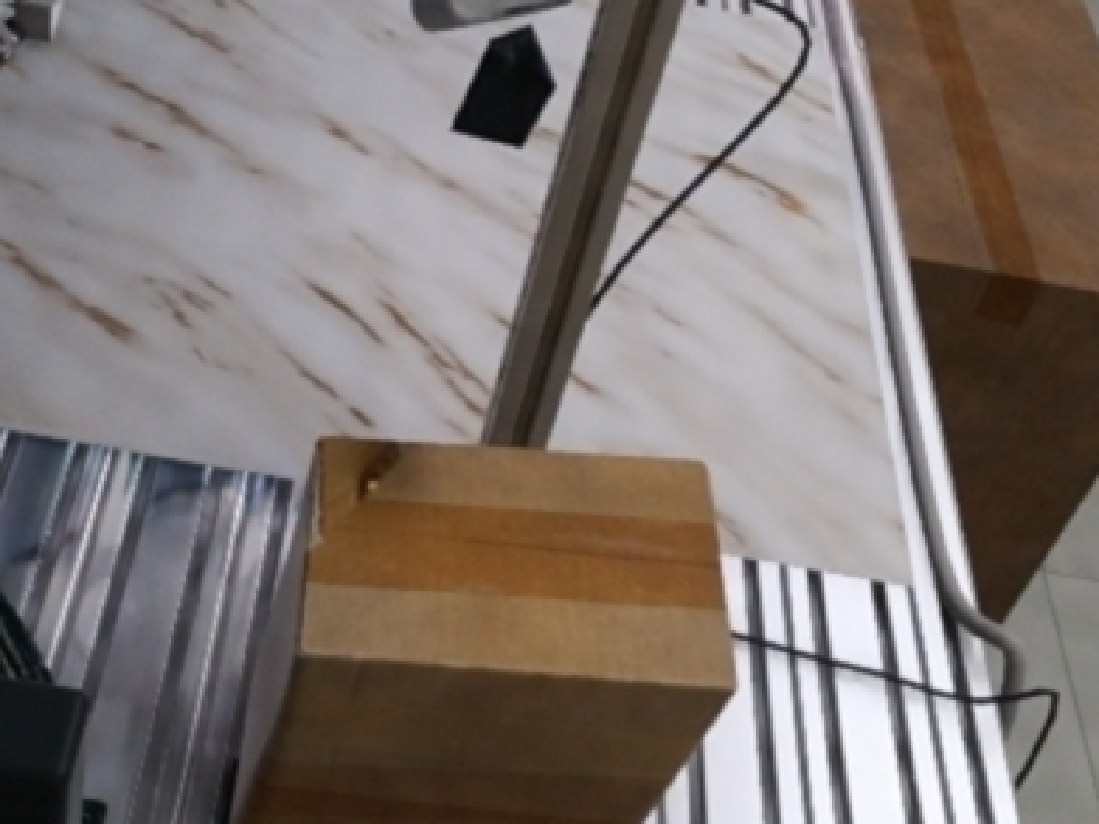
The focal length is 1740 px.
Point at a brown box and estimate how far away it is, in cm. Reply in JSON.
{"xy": [383, 696], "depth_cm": 72.3}
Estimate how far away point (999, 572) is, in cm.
194.6
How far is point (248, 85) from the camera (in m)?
1.30
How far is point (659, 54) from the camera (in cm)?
75.5
